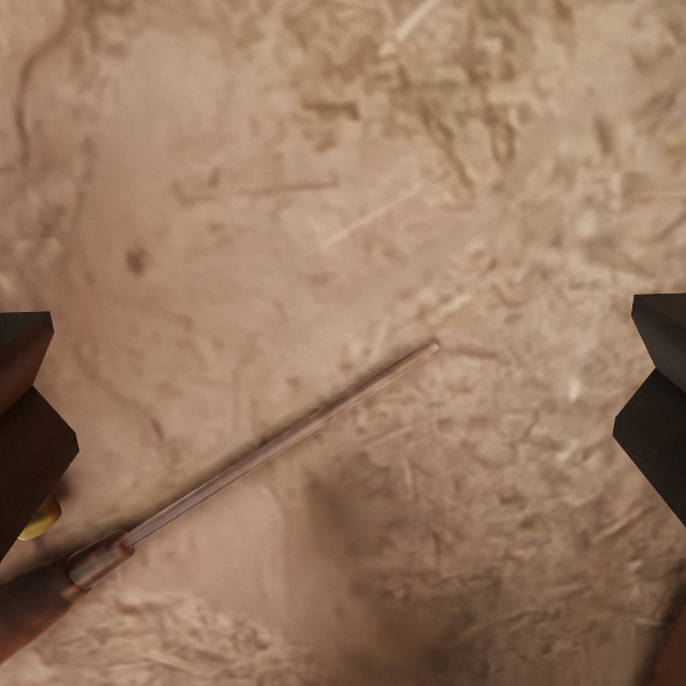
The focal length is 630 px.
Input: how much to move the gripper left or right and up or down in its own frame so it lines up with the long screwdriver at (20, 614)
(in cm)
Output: left 15.9 cm and down 20.6 cm
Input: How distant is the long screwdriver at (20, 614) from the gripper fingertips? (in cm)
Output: about 29.9 cm
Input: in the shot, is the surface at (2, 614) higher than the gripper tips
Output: no
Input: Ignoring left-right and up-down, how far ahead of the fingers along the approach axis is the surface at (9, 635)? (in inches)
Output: about 5.7 in
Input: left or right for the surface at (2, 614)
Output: left
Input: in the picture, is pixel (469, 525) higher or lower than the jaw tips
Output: lower
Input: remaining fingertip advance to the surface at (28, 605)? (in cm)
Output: about 15.1 cm
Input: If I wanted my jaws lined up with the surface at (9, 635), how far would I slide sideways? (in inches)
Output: left 6.5 in
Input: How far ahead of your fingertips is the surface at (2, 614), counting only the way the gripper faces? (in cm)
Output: about 14.9 cm
